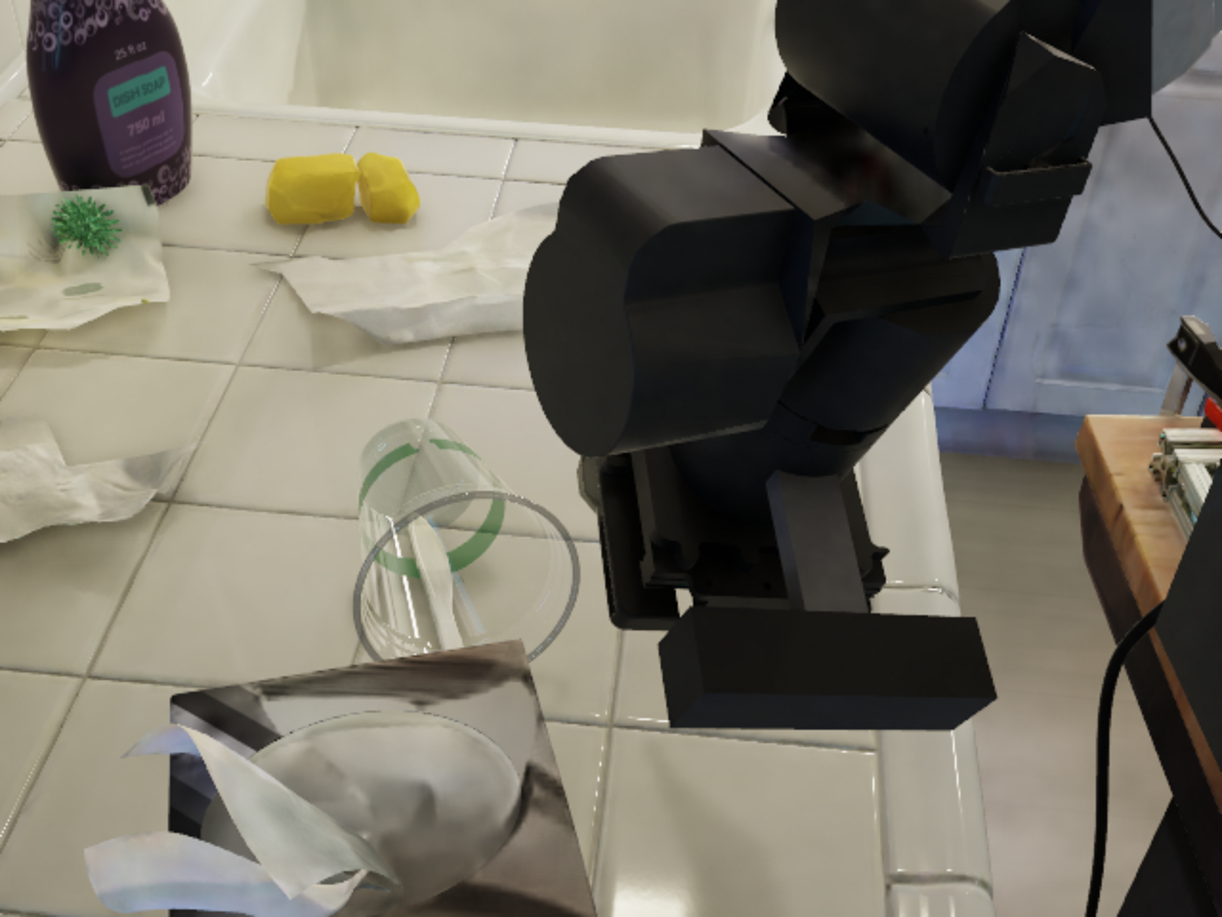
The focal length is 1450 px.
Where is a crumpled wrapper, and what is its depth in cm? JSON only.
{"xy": [31, 300], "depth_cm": 82.0}
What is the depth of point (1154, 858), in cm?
96.8
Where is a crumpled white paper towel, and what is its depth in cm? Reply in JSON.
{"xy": [102, 488], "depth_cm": 69.3}
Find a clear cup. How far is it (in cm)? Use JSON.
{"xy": [422, 469], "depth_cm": 61.0}
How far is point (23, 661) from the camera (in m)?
0.617
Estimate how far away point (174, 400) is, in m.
0.758
